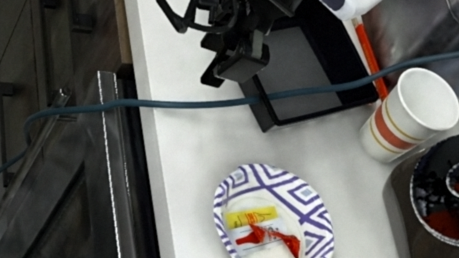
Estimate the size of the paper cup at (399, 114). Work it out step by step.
Physical span: about 13.3 cm
Edges: (358, 137), (451, 87)
Apparent span = sqrt((451 - 358)^2 + (137 - 87)^2) = 106 px
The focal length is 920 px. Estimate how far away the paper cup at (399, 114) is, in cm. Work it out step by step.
Depth = focal length * physical span / apparent span = 920 * 13.3 / 106 = 115.4 cm
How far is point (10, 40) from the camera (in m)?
1.824
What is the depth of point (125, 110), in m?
1.135
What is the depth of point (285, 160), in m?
1.121
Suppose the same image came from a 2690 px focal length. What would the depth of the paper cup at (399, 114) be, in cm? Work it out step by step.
Depth = focal length * physical span / apparent span = 2690 * 13.3 / 106 = 337.5 cm
